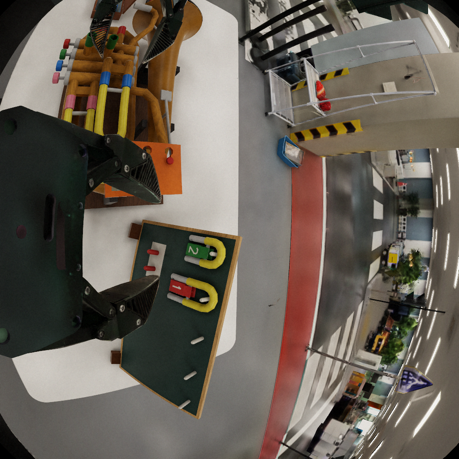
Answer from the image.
1. In image space from the wrist cam, does the gripper go up or down toward the yellow u-shaped tube at (218, 258)?
down
2. How much more forward travel do the fingers need to be level with the yellow u-shaped tube at (218, 258)?
0.107 meters
3. Sideways, where's the yellow u-shaped tube at (218, 258) compared to the fingertips?
0.038 meters right
4. Say the move that gets the fingers lined up with the point at (50, 356).
0.308 meters left, then 0.245 meters down
5. Is the closest approach of the TCP's axis to the point at (179, 276) within 0.027 meters? (yes/no)
no
6. Please estimate the fingertips' distance from the green tag at (193, 249).
0.132 meters
7. How far ahead along the tool axis is the point at (90, 235) from the TCP?
0.118 meters
